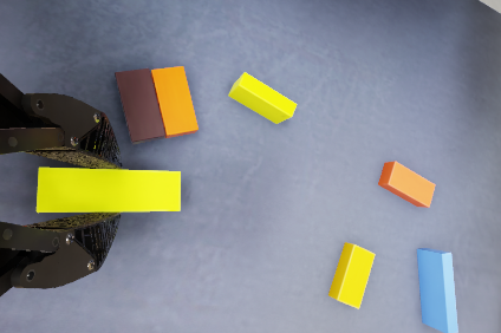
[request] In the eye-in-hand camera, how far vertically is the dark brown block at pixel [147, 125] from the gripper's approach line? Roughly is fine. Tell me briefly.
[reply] Looks like 5cm up.
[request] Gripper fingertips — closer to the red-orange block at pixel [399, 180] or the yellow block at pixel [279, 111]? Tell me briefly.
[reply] The yellow block is the closer one.
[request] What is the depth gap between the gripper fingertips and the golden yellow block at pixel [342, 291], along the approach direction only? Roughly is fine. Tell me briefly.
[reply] About 10cm.
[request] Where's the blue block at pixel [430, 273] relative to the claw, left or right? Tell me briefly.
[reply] Right, that's it.
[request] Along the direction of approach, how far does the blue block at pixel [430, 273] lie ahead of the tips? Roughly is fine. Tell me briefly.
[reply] About 14cm.
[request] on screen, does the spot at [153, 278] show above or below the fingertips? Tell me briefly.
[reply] The spot at [153, 278] appears below the fingertips in the image.
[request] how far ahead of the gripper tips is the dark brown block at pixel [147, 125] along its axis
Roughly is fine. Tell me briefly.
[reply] 3cm.
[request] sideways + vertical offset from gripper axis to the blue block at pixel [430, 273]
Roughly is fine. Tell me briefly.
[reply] Move 30cm right and 9cm down.
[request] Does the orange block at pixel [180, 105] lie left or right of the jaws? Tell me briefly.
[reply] I'm going with right.
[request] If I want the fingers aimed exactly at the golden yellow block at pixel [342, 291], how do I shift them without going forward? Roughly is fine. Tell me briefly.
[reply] 19cm right and 10cm down, roughly.
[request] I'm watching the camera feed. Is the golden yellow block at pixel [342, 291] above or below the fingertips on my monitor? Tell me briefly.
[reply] The golden yellow block at pixel [342, 291] appears below the fingertips in the picture.
